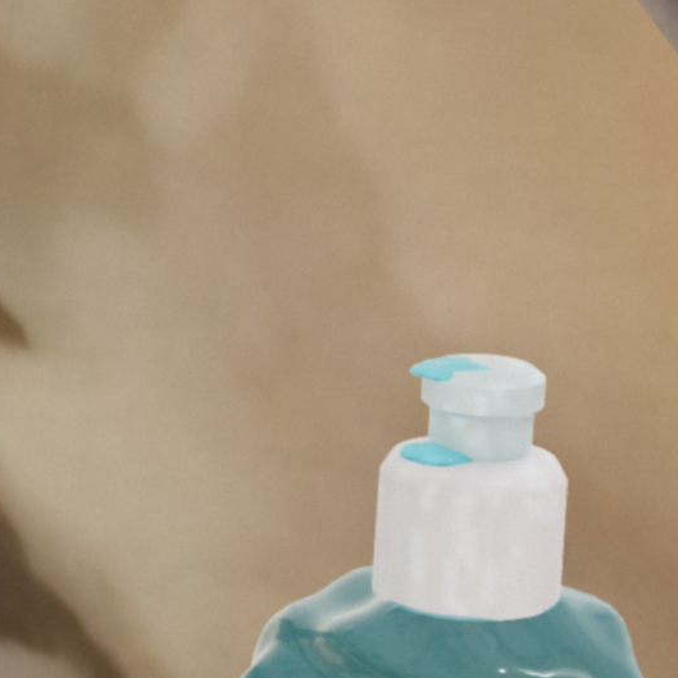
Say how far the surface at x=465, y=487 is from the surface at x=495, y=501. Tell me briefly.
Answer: As the crow flies, the surface at x=465, y=487 to the surface at x=495, y=501 is 0.2 inches.
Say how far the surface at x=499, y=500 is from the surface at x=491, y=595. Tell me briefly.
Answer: As the crow flies, the surface at x=499, y=500 to the surface at x=491, y=595 is 0.6 inches.
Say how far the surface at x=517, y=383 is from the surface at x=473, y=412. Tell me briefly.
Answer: As the crow flies, the surface at x=517, y=383 to the surface at x=473, y=412 is 0.3 inches.
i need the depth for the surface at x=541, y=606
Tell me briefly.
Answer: Measured from the camera, the surface at x=541, y=606 is 19.3 inches away.
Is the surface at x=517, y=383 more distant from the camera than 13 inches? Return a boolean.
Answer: true
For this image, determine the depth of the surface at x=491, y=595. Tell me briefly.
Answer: The distance between the lens and the surface at x=491, y=595 is 19.0 inches.
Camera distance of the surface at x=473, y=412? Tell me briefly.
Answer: The distance between the lens and the surface at x=473, y=412 is 19.0 inches.
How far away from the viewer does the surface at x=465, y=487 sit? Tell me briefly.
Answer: The surface at x=465, y=487 appears at a camera distance of 18.9 inches.
